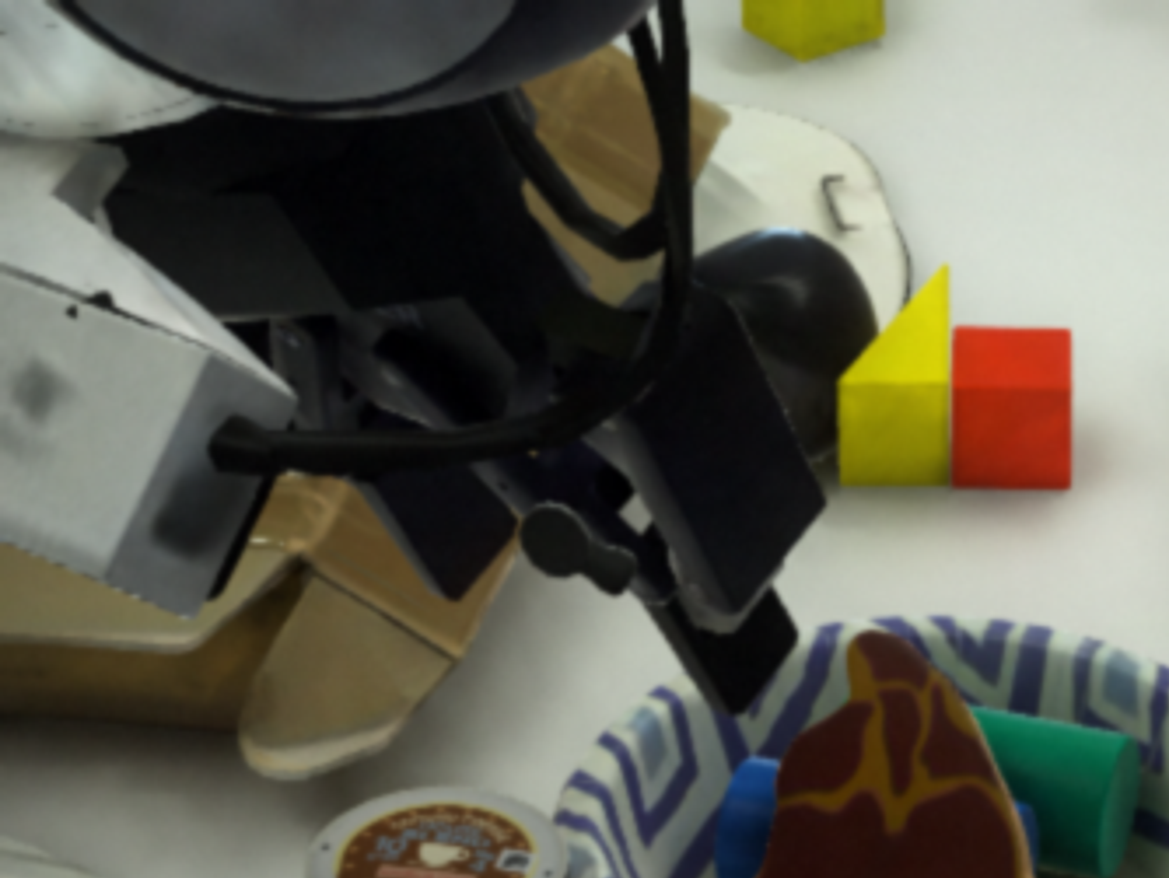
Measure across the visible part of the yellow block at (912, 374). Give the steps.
True size ≈ 2.4 cm
Edge pixels: (847, 374), (948, 374)
Size in the image = 948 − 847 = 101 px
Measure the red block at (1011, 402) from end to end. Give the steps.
True size ≈ 3.9 cm
Edge pixels: (1011, 328), (1011, 488)
Size in the image = 488 − 328 = 160 px
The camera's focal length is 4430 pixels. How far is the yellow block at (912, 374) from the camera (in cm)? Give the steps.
Depth = focal length × true size ÷ size in the image = 4430 × 2.4 ÷ 101 = 105.3 cm
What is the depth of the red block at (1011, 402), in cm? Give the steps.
Depth = focal length × true size ÷ size in the image = 4430 × 3.9 ÷ 160 = 108.0 cm
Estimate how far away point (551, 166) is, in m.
0.65
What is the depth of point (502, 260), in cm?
72.1
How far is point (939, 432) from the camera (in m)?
1.05
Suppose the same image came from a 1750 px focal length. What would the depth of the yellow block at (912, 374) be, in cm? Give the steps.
Depth = focal length × true size ÷ size in the image = 1750 × 2.4 ÷ 101 = 41.6 cm
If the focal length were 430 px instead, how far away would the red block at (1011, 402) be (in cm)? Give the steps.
Depth = focal length × true size ÷ size in the image = 430 × 3.9 ÷ 160 = 10.5 cm
